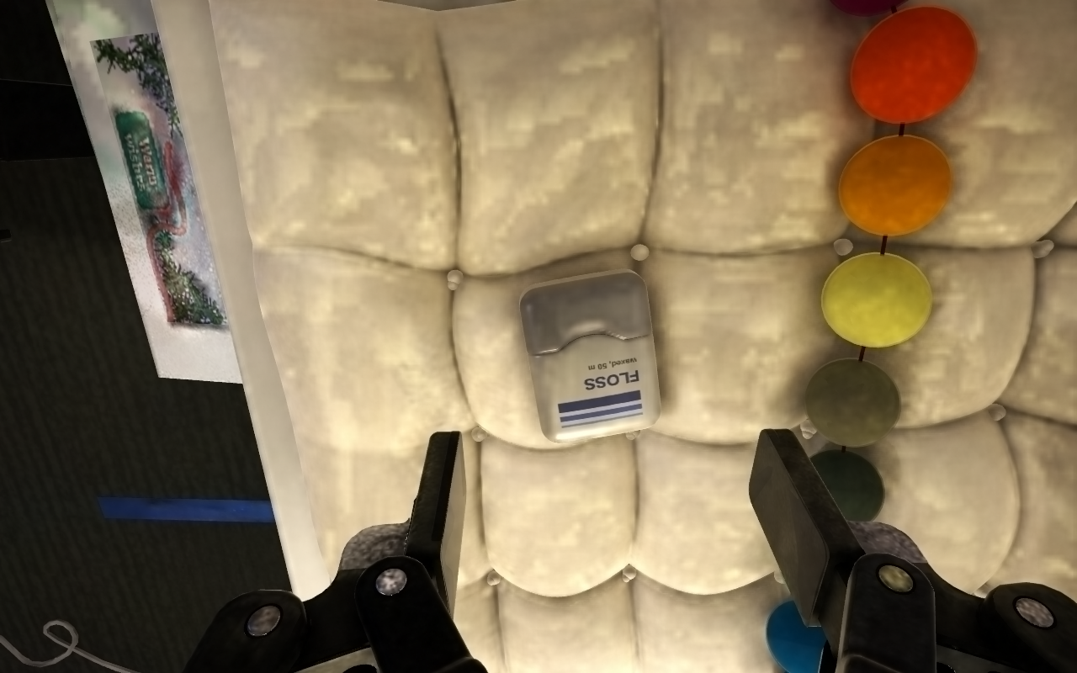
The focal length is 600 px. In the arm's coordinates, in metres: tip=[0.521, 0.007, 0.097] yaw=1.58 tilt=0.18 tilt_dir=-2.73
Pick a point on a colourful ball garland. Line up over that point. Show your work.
Colourful ball garland: at (876, 302)
Going straight down, the gripper lands at: (601, 373)
Offset right in the image ≈ 0.078 m
Offset up in the image ≈ 0.026 m
Image right, in the arm's axes = (cos(yaw), sin(yaw)) = (cos(1.58), sin(1.58)) = (-0.009, 1.000)
Image up, in the arm's axes = (-sin(yaw), cos(yaw)) = (-1.000, -0.009)
Move = offset right × image right + offset up × image up = 0.078 × (-0.009, 1.000) + 0.026 × (-1.000, -0.009) = (-0.027, 0.078) m
Target = tip + move = (0.521, 0.007) + (-0.027, 0.078) = (0.494, 0.085) m
Length of the move = √((-0.027)² + 0.078²) = 0.083 m
Lined up already (within 0.02 m)? 0.083 ≥ 0.02, so no
